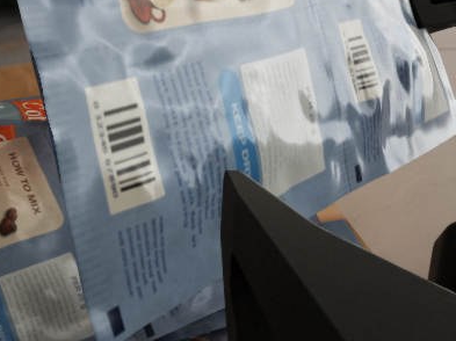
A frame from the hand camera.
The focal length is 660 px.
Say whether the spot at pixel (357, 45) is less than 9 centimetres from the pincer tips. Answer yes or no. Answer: No
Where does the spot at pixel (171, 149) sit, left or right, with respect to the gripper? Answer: Right
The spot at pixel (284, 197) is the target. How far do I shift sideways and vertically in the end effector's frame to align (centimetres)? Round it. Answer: 5 centimetres right, then 6 centimetres down
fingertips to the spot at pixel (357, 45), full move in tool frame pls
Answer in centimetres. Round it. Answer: 9 centimetres right, then 3 centimetres down, then 15 centimetres forward
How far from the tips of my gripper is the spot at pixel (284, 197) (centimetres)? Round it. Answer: ~12 centimetres
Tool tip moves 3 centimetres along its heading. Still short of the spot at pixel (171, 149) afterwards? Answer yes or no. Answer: Yes
